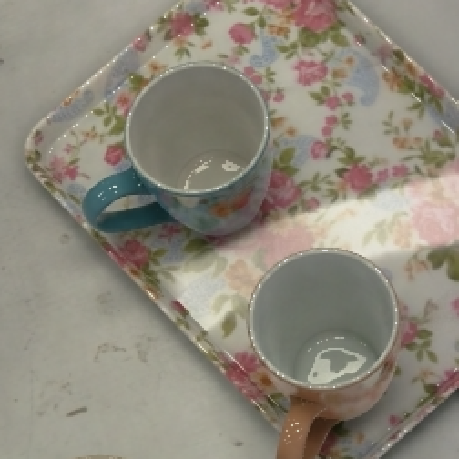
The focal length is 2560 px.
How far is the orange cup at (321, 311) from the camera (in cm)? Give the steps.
Physical size ≈ 10.2 cm
Edges: (308, 249), (345, 420)
Size in pixels = √((345 - 308)² + (420 - 249)²) = 175 px
Distance = focal length · physical size / size in pixels = 2560 · 10.2 / 175 = 149.2 cm
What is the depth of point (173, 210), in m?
1.469
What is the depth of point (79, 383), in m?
1.517
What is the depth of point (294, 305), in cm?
144.9
